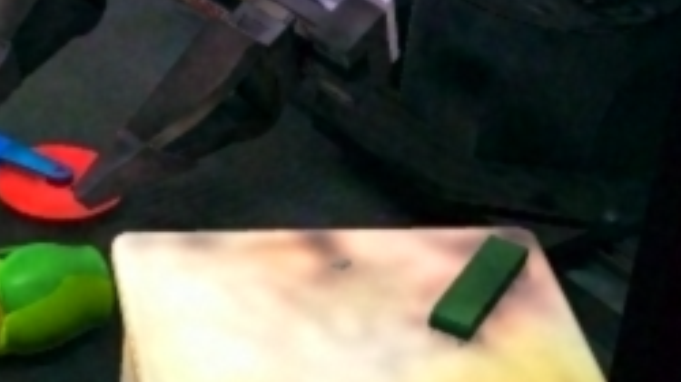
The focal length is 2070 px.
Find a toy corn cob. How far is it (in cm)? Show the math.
Location: (72, 279)
Edge pixels: (20, 245), (42, 351)
Apparent size = sqrt((42 - 20)**2 + (351 - 245)**2) = 108 px
Actual size ~ 4.3 cm
Distance = focal length * actual size / apparent size = 2070 * 4.3 / 108 = 82.4 cm
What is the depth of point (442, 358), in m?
0.670
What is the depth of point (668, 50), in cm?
93.9
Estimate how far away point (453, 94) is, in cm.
94.4
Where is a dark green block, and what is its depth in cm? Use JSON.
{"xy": [472, 309], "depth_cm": 68.1}
